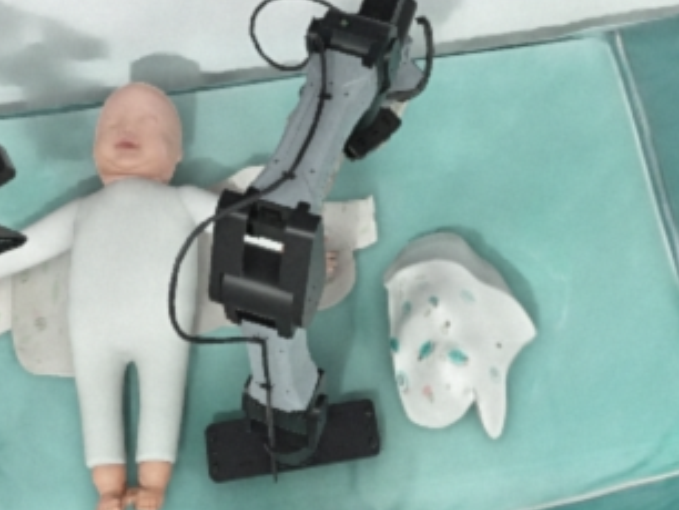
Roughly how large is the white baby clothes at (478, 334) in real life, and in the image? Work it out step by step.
True span ≈ 17.4 cm
Endpoints: (390, 343), (534, 329)
Span in pixels = sqrt((534 - 390)^2 + (343 - 329)^2) = 145 px
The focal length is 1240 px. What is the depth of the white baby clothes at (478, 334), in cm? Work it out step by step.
Depth = focal length * true span / span in pixels = 1240 * 17.4 / 145 = 148.8 cm
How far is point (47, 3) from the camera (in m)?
1.532
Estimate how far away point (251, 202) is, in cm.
107.1
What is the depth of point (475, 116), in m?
1.648
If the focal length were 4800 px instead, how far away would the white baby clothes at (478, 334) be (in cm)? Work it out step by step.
Depth = focal length * true span / span in pixels = 4800 * 17.4 / 145 = 576.0 cm
